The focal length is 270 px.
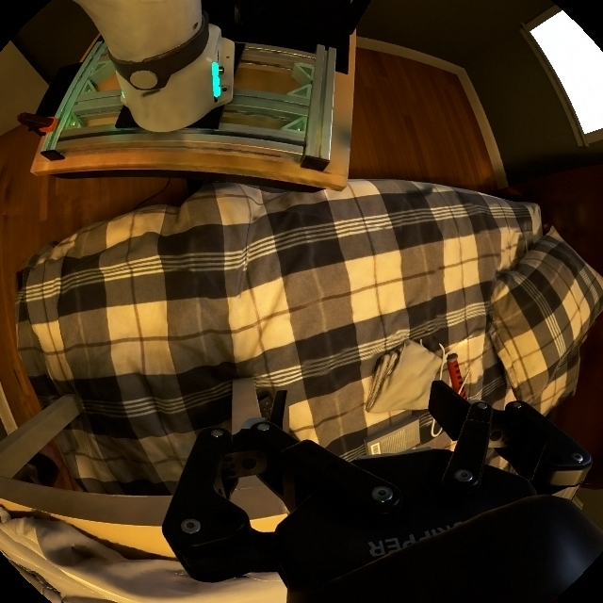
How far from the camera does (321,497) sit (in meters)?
0.064

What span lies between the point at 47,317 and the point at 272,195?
0.674 m

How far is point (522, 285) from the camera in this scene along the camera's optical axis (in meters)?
0.662

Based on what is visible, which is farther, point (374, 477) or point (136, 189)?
point (136, 189)

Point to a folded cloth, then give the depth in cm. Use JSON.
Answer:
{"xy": [406, 381], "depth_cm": 67.4}

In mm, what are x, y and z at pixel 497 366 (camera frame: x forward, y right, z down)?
(778, 707, 233)

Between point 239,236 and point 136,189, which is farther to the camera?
point 136,189

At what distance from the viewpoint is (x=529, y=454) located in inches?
2.84

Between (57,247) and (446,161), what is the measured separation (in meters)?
1.971

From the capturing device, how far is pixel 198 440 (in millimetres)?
88

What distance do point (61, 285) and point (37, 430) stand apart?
13.29 inches

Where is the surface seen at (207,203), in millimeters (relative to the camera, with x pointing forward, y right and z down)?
(538, -204, -215)

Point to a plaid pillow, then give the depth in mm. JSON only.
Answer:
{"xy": [565, 285], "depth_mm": 594}

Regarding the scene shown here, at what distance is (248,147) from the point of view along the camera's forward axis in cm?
33.8

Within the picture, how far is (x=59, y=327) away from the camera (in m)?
0.449

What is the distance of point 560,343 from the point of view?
57.7 centimetres

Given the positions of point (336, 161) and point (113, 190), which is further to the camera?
point (113, 190)

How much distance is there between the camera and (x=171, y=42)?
0.522ft

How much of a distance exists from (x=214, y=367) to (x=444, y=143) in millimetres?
1849
